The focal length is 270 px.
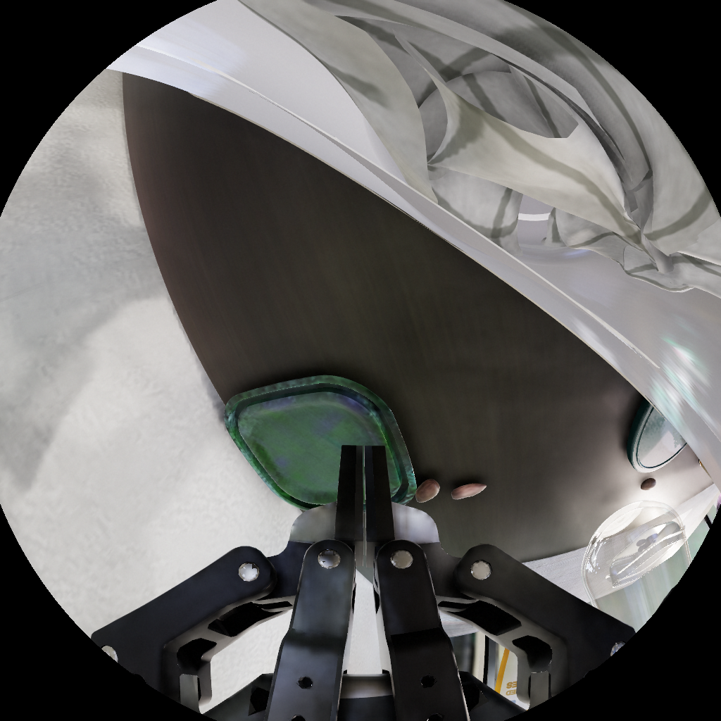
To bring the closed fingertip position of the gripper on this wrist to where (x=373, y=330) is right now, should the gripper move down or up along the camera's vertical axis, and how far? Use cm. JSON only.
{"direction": "up", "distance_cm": 5.0}

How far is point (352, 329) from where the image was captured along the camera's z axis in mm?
102

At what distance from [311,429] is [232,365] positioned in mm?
51

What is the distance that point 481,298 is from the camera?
0.087 meters

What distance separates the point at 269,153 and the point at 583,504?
25.9cm

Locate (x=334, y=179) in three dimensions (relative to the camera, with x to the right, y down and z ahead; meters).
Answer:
(-0.009, -0.065, 0.080)

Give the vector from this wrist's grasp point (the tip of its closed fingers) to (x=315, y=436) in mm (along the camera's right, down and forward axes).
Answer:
(-23, -1, 32)

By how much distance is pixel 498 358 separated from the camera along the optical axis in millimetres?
94

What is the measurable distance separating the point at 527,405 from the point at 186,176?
0.190 meters

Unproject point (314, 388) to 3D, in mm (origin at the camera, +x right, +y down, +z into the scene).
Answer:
(-20, 12, 116)

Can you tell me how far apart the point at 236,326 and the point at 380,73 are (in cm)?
11.8

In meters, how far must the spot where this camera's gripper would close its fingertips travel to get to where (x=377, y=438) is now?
0.022

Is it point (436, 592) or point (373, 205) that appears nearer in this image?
point (436, 592)

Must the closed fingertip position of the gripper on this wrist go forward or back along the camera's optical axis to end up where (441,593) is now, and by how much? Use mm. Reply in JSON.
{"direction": "back", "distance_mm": 51}

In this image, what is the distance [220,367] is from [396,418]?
0.092 metres

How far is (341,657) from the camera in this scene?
26mm

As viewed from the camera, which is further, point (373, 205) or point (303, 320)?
point (303, 320)

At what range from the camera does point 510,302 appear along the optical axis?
0.085 metres

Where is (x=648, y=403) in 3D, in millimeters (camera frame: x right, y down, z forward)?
(146, 22, 77)

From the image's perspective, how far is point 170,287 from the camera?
11.3cm

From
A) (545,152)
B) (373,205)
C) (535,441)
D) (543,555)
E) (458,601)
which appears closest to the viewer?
(545,152)

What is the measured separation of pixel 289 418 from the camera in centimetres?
12.5

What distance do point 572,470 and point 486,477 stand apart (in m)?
0.054

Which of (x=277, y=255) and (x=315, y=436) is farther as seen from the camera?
(x=315, y=436)

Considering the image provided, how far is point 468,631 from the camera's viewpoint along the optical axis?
25.8 cm

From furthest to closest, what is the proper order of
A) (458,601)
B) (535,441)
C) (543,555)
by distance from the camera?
(543,555) → (535,441) → (458,601)

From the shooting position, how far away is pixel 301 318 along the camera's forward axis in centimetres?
10.5
